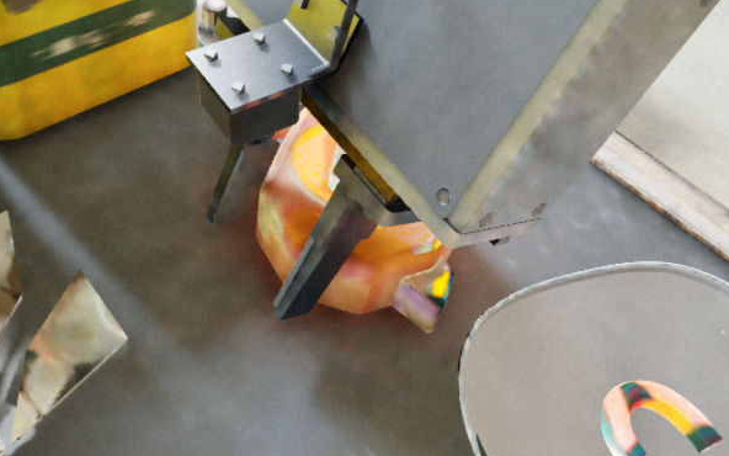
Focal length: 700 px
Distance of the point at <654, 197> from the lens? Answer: Somewhere near 369 mm.
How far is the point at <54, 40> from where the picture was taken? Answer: 306 mm from the camera.
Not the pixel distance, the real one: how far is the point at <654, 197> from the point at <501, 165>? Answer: The distance is about 227 mm.
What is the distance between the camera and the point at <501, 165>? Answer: It's about 174 mm away.
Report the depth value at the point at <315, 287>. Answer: I'd say 261 mm.
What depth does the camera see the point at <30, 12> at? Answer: It's roughly 290 mm from the lens.
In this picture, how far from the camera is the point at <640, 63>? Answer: Close to 175 mm.
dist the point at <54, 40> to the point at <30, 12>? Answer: Roughly 18 mm in a straight line.
